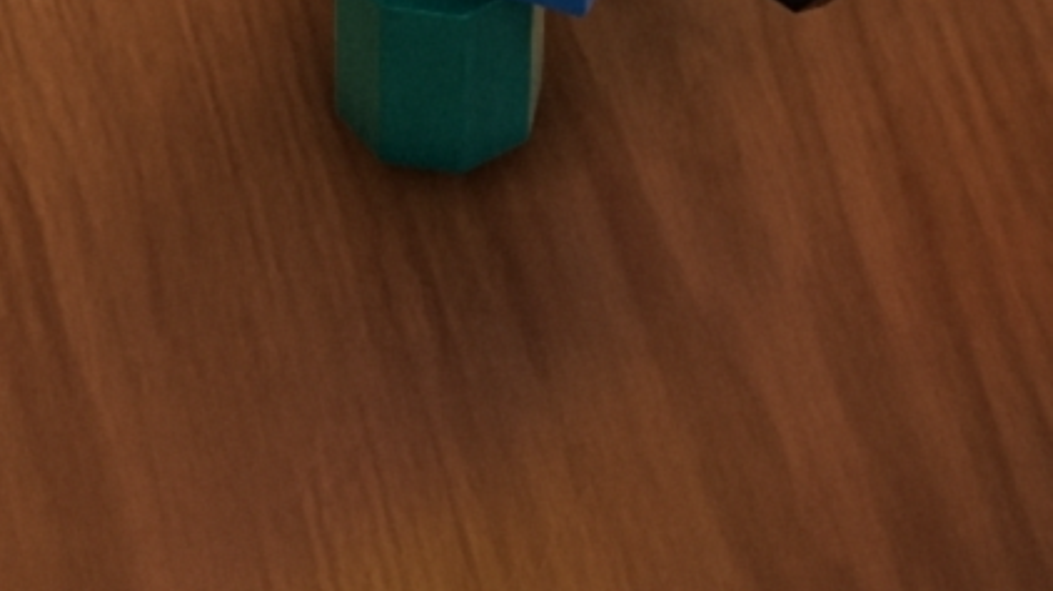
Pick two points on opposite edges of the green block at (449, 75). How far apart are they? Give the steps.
Physical size ≈ 3.7 cm
Edges: (334, 49), (538, 96)
Apparent size = √((538 - 334)² + (96 - 49)²) = 209 px
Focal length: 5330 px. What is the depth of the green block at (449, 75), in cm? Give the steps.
Distance from the camera = focal length · physical size / apparent size = 5330 · 3.7 / 209 = 94.4 cm
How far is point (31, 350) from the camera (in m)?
0.92
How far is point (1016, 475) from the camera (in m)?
0.89
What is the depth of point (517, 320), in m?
0.92
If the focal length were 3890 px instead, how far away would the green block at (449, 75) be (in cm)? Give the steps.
Distance from the camera = focal length · physical size / apparent size = 3890 · 3.7 / 209 = 68.9 cm
